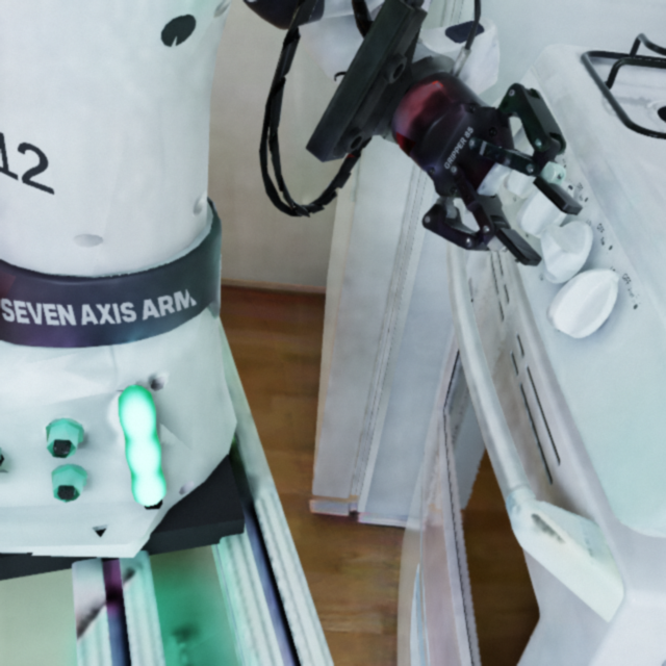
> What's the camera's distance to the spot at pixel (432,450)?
1080 mm
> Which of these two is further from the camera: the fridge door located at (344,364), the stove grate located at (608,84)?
The fridge door
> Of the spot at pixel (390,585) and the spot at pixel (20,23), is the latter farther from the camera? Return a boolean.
False
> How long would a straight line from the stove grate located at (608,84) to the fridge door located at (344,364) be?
646 mm
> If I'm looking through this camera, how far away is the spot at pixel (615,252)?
560 mm
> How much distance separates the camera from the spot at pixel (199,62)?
312 mm
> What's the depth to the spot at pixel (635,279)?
525 mm
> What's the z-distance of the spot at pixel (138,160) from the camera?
318 mm
